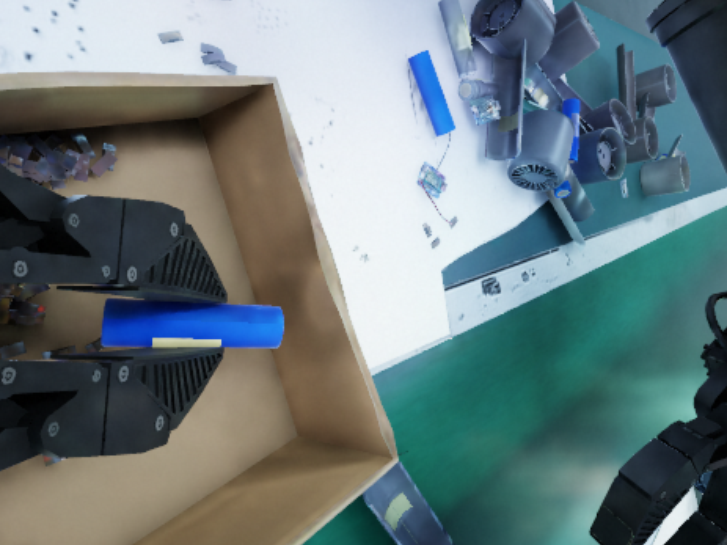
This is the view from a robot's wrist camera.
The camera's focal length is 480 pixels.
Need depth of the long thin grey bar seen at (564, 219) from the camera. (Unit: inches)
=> 21
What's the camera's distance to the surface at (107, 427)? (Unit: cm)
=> 13
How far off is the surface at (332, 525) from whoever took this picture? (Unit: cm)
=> 34
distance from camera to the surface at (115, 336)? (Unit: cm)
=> 19
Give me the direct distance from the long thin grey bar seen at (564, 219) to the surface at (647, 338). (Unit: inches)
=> 16
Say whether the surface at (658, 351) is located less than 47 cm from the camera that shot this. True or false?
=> False.
